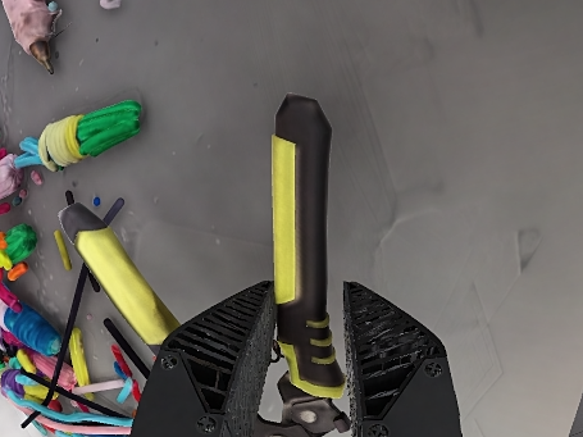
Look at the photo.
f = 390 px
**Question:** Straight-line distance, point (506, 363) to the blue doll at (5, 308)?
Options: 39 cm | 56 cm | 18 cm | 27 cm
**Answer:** 39 cm

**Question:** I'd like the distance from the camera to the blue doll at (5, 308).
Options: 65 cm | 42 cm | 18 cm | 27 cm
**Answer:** 27 cm

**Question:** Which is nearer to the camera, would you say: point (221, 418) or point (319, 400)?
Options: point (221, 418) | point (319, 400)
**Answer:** point (221, 418)

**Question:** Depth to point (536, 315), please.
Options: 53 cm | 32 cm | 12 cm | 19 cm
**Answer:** 19 cm

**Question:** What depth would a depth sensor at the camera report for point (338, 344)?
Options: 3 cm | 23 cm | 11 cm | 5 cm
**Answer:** 23 cm

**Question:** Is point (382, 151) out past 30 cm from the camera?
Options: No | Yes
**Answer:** No

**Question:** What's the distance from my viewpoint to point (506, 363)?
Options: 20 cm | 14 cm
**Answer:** 20 cm

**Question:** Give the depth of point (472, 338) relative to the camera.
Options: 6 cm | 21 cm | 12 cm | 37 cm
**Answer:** 21 cm

